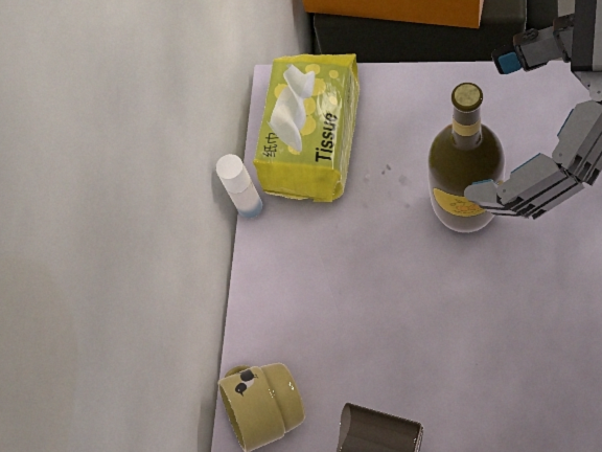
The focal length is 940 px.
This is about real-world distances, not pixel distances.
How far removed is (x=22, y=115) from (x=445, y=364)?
0.62 metres

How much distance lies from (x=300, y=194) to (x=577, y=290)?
1.129ft

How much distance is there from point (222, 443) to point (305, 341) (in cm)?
15.1

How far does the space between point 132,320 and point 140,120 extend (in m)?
0.18

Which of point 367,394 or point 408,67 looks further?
point 408,67

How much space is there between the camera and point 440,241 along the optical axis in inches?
44.56

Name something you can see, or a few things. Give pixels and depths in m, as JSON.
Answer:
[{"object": "yellow mug", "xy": [255, 392], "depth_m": 1.011}, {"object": "white bottle", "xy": [251, 205], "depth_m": 1.150}, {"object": "tissue", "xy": [297, 89], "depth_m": 1.104}, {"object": "olive green glass bottle", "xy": [470, 153], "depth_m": 0.971}]

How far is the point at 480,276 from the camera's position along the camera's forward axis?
3.635 ft

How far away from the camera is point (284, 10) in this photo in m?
1.51

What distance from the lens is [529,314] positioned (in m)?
1.08

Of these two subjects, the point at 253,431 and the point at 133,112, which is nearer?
the point at 133,112

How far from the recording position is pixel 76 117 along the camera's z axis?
2.328 ft

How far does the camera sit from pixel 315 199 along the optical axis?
3.753ft

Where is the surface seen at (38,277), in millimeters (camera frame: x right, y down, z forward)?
(-181, 36, 649)

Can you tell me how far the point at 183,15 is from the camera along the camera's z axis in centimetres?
97.2

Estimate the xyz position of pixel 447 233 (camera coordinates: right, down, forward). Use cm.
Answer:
(17.7, 0.9, 113.4)

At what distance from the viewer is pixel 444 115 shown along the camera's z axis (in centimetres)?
119.3

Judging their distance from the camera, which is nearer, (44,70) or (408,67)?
(44,70)
